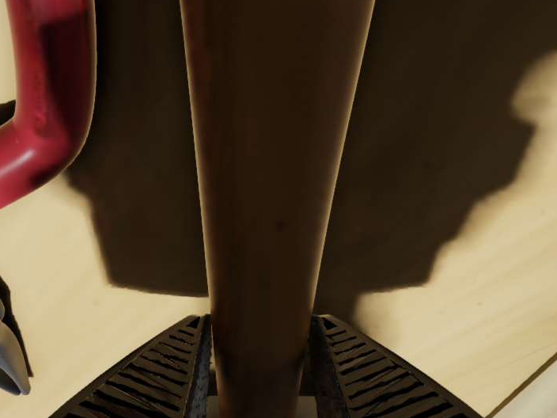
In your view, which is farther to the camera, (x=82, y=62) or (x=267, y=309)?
(x=267, y=309)

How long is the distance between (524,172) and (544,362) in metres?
0.084

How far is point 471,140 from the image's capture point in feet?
0.387

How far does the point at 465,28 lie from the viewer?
0.100 m

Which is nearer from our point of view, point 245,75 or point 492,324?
point 245,75

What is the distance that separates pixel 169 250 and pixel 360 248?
0.151 feet

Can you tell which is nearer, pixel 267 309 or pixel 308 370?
pixel 267 309

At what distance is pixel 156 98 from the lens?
0.107 m

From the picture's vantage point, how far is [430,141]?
4.63 inches

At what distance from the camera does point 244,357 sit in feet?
0.402

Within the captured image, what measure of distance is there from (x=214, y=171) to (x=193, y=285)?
67mm

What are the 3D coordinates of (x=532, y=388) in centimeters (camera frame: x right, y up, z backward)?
(8.0, -5.7, -18.8)

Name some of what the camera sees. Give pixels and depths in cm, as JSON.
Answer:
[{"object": "pliers", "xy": [53, 32], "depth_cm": 8.3}]

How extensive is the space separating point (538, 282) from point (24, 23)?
134mm

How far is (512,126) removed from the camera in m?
0.116

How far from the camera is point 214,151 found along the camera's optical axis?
0.276 ft

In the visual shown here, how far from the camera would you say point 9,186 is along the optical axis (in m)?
0.100

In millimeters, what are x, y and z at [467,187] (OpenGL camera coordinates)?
(41, 5, -127)
